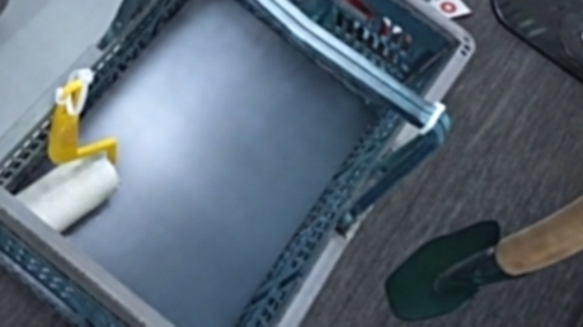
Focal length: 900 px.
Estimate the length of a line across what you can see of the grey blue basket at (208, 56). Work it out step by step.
Actual span ~ 20.2 cm
Edges: (95, 43), (349, 240)
Span in pixels = sqrt((349 - 95)**2 + (240 - 43)**2) = 321 px
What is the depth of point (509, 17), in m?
0.837
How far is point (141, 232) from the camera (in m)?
0.664
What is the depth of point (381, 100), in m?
0.474
